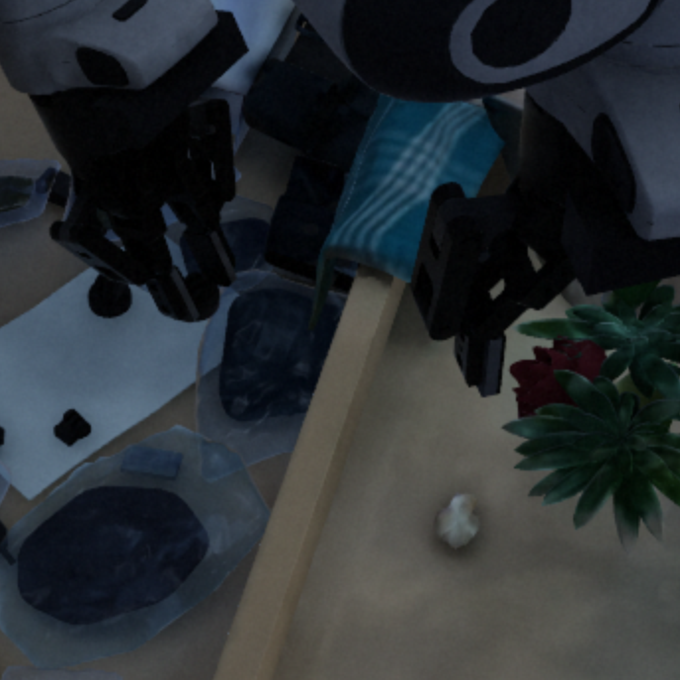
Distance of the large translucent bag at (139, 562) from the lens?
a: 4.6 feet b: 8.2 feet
a
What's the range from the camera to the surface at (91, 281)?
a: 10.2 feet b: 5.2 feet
b
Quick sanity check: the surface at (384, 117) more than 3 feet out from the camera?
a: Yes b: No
a
